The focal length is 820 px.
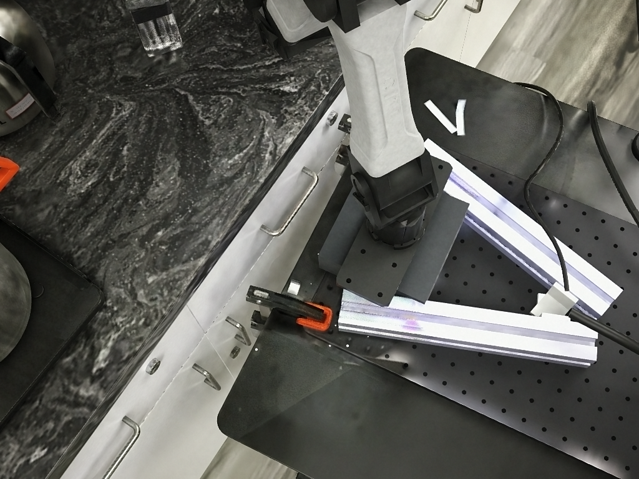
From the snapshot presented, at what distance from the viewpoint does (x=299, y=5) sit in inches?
31.80

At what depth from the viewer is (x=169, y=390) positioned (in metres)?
1.103

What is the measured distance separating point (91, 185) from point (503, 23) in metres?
1.252

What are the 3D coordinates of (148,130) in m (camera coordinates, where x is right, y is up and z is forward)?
(-0.208, 0.132, 0.994)

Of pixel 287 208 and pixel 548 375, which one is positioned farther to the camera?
pixel 287 208

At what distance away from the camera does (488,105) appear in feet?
3.676

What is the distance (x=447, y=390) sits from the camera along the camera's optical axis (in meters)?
0.977

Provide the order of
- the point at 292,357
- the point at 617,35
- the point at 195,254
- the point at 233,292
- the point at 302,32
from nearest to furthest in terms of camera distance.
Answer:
1. the point at 302,32
2. the point at 195,254
3. the point at 292,357
4. the point at 233,292
5. the point at 617,35

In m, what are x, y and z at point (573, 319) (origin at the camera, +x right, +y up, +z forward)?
(0.285, -0.089, 0.918)

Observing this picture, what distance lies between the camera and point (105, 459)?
101.9cm

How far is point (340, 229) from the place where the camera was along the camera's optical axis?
3.283ft

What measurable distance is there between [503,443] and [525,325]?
14.2 centimetres

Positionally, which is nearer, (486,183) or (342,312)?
(342,312)

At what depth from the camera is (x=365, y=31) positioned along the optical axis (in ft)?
2.289

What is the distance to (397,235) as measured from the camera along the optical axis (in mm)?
932

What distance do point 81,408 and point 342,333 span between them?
318 mm

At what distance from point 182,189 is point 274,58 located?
8.15 inches

